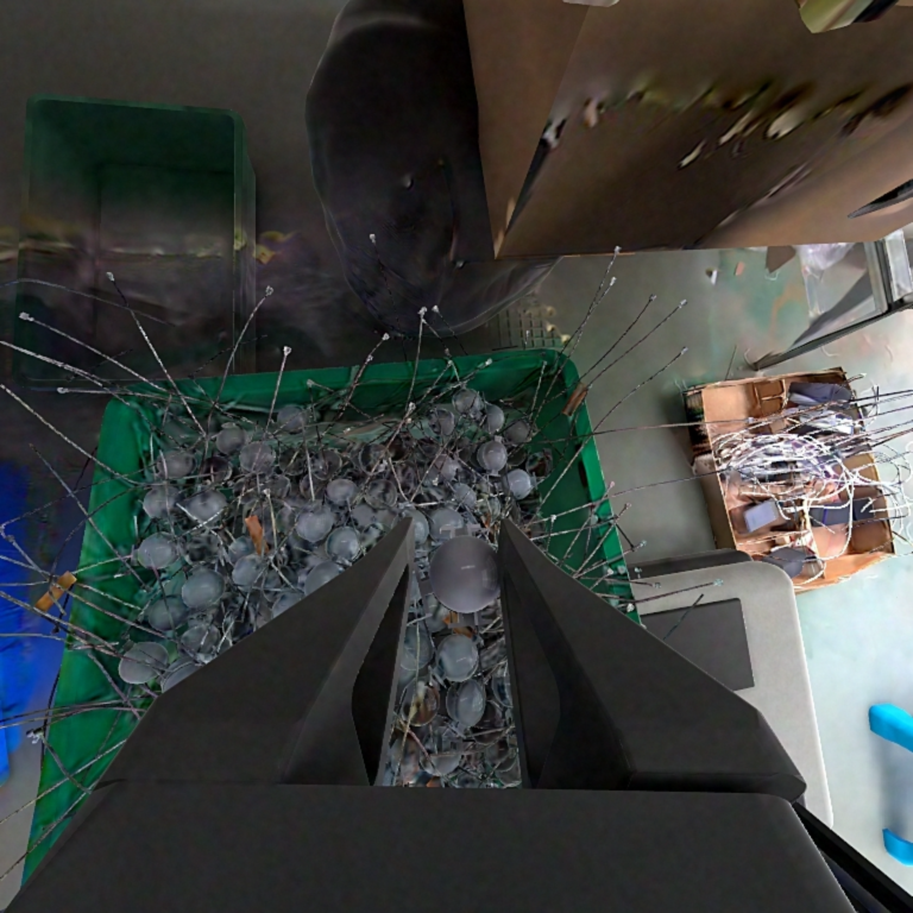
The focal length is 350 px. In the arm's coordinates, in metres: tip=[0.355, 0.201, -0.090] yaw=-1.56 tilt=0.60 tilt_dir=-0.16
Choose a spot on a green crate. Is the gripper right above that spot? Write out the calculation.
Green crate: at (202, 570)
Going straight down, the gripper lands at: (454, 529)
Error right in the image ≈ -0.157 m
Error up in the image ≈ -0.046 m
Image right, in the arm's axes = (cos(yaw), sin(yaw)) = (cos(-1.56), sin(-1.56)) = (0.011, -1.000)
Image up, in the arm's axes = (-sin(yaw), cos(yaw)) = (1.000, 0.011)
Move = error right * image right + error up * image up = -0.157 * (0.011, -1.000) + (-0.046) * (1.000, 0.011) = (-0.048, 0.156) m
Goal = tip + move = (0.355, 0.201) + (-0.048, 0.156) = (0.307, 0.357) m
Distance to move = sqrt((-0.048)^2 + 0.156^2) = 0.163 m
Lined up (within 0.02 m)? 0.163 >= 0.02, so no
